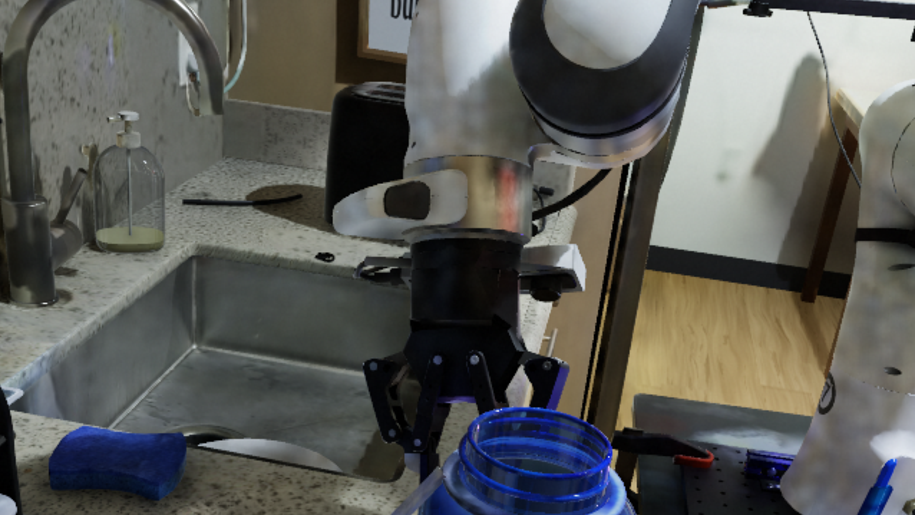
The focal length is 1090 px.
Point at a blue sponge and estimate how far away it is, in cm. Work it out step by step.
Position in the image: (89, 459)
Edge pixels: (49, 458), (184, 467)
Size in the image = sqrt((184 - 49)^2 + (467 - 458)^2) = 135 px
True size: about 10.9 cm
Depth = focal length * true size / size in the image = 1090 * 10.9 / 135 = 88.0 cm
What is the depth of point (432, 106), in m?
0.702
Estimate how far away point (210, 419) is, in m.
1.355
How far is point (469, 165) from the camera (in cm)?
69.0
